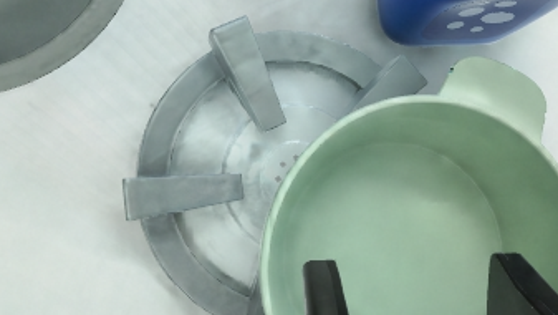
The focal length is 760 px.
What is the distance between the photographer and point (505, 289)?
0.155 meters

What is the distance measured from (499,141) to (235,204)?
107 millimetres

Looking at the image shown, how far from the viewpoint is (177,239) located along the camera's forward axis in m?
0.311

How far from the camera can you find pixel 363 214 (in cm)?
30.1

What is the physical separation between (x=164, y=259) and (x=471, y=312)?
0.126 m

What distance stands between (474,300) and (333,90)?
0.346ft

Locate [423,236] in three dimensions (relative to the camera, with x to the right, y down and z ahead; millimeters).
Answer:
(58, 31, 305)

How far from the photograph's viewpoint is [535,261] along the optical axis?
0.298 m

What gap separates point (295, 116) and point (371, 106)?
0.063m

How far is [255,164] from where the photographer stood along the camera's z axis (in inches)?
12.36

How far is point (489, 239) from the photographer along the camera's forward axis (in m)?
0.310

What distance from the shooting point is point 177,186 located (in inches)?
11.74

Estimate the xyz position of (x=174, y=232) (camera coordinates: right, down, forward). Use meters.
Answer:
(-0.043, 0.031, 0.311)

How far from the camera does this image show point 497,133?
27.9 cm

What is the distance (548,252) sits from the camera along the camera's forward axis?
291mm

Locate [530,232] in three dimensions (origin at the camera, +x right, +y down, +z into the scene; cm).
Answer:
(9.9, 2.9, 29.9)

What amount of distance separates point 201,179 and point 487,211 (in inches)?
4.61
